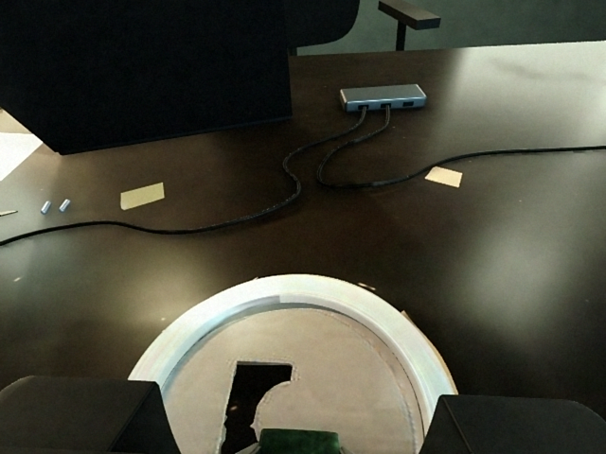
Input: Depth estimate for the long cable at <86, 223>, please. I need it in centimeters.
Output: 33.9 centimeters.
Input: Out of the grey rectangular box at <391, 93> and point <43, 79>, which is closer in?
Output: Point <43, 79>.
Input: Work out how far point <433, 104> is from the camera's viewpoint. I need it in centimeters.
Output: 50.5 centimeters.
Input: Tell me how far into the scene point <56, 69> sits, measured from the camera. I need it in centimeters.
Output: 33.1 centimeters.
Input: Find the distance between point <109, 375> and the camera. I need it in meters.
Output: 0.234 meters.
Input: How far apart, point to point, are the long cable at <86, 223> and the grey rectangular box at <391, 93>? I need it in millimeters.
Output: 397 millimeters.
